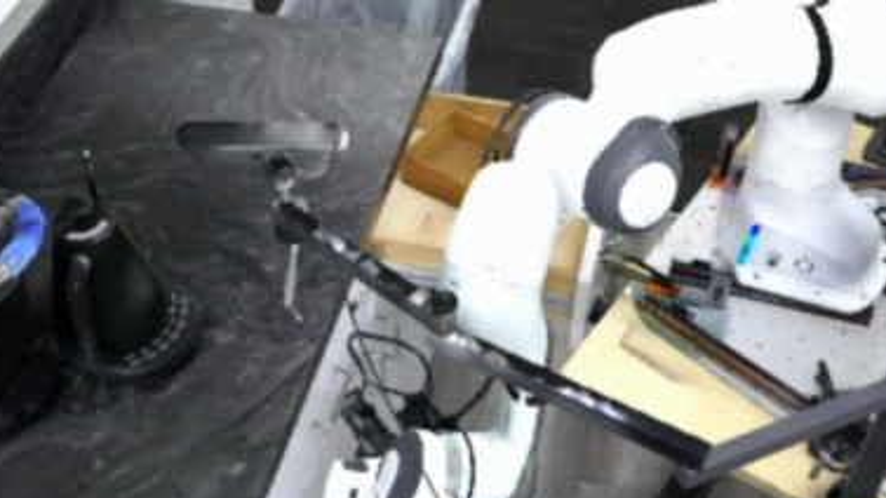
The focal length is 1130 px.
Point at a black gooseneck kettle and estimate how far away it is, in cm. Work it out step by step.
Pixel: (90, 301)
Edge pixels: (52, 307), (154, 268)
Size in pixels = sqrt((154 - 52)**2 + (307 - 268)**2) = 109 px
Real size ~ 13.4 cm
Depth = focal length * real size / size in pixels = 1130 * 13.4 / 109 = 138.9 cm
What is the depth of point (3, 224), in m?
1.212
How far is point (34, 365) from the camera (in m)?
1.438
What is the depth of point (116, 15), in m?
1.978
